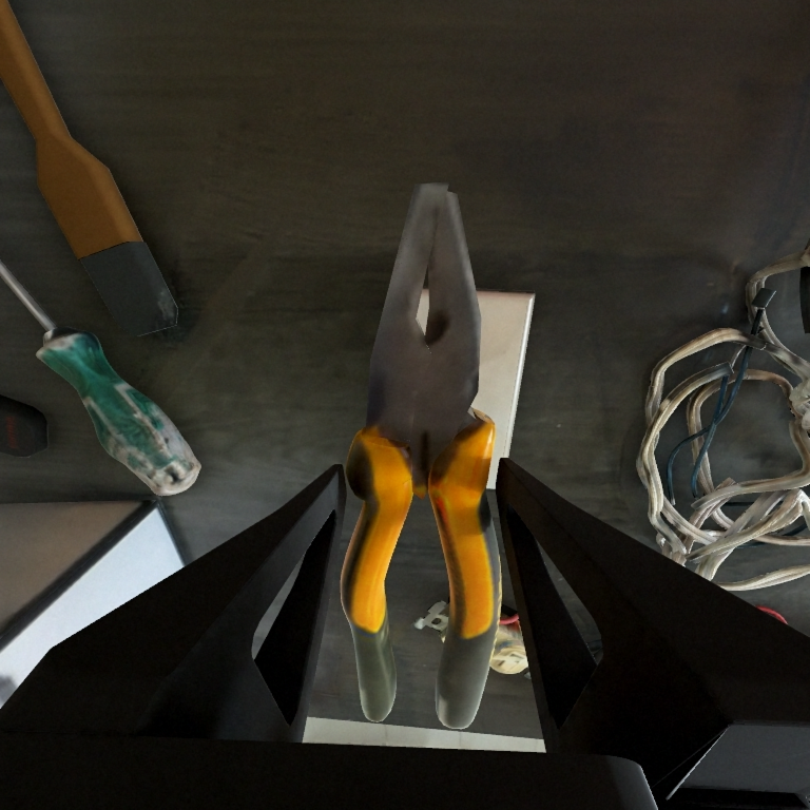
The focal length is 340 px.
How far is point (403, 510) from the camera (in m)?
0.107
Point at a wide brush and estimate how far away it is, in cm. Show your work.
Location: (123, 253)
Edge pixels: (39, 189), (96, 158)
Size in pixels = sqrt((96 - 39)^2 + (189 - 158)^2) = 65 px
Real size: about 3.4 cm
Distance from the camera = focal length * real size / size in pixels = 340 * 3.4 / 65 = 17.8 cm
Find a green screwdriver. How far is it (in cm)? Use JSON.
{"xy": [127, 430], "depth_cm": 19.5}
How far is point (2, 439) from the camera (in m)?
0.224
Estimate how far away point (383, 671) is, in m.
0.136
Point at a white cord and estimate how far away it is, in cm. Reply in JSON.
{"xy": [699, 515], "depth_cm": 20.7}
